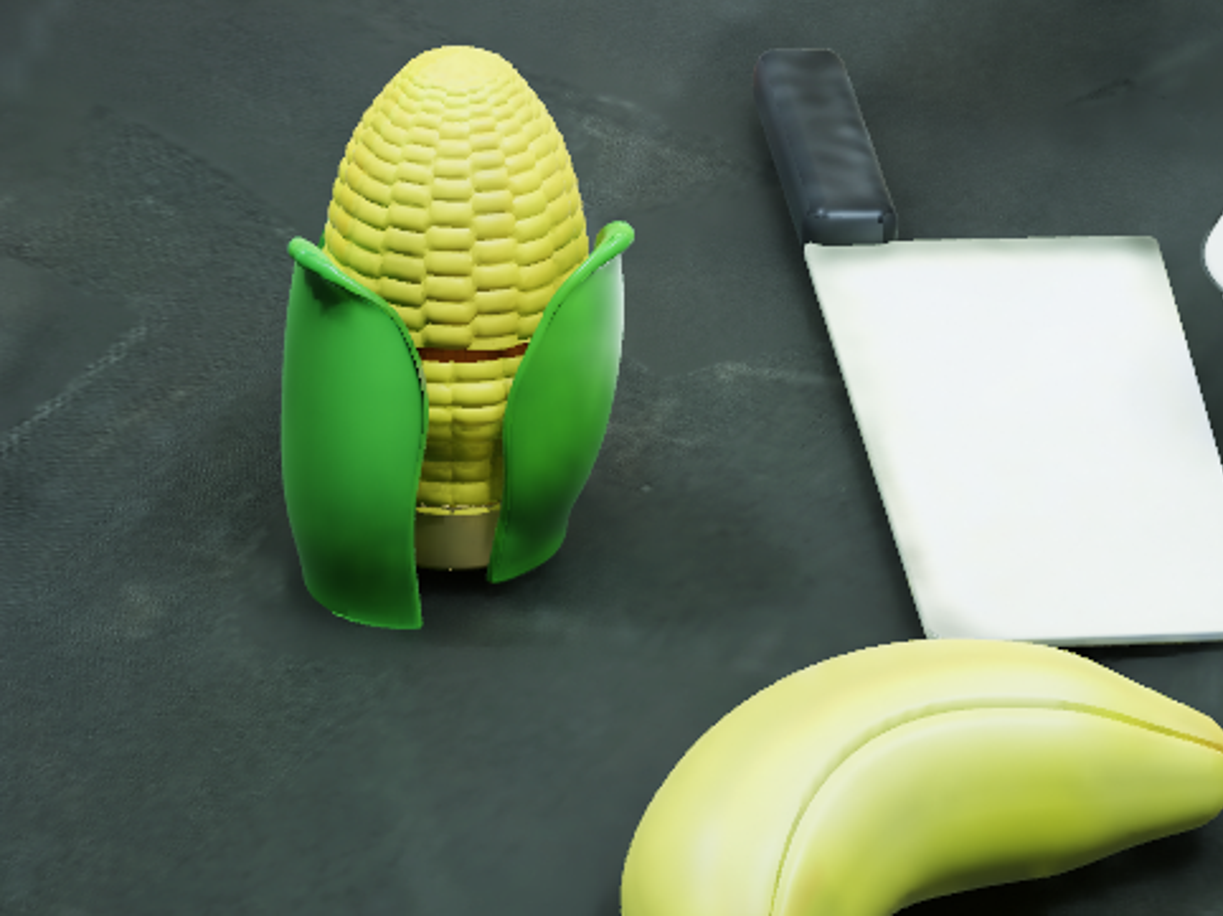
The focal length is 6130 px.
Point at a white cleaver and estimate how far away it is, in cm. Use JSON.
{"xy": [978, 381], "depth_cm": 93.4}
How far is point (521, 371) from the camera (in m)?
0.866
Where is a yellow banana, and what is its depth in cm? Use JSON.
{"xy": [838, 742], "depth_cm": 80.4}
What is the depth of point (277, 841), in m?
0.836
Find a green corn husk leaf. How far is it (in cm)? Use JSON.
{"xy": [336, 407], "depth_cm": 86.6}
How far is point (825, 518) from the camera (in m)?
0.909
